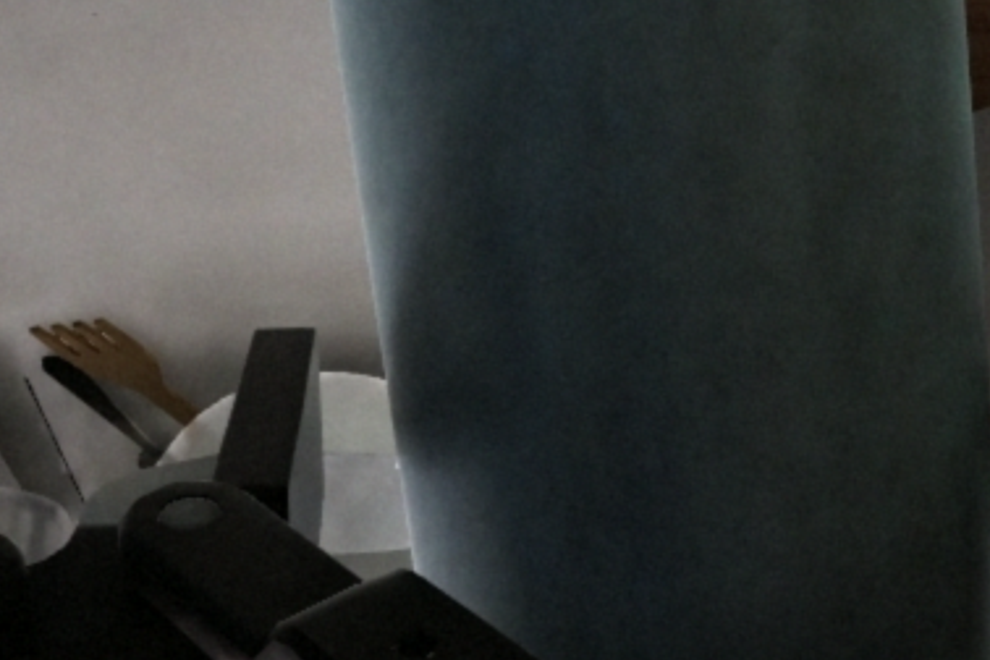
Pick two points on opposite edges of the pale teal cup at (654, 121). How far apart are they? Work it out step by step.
Physical span ≈ 6.8 cm
Endpoints: (350, 143), (971, 100)
Span in the image = √((971 − 350)² + (143 − 100)²) = 622 px
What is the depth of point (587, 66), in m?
0.138
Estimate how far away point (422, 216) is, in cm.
14.7
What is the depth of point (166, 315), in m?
0.445
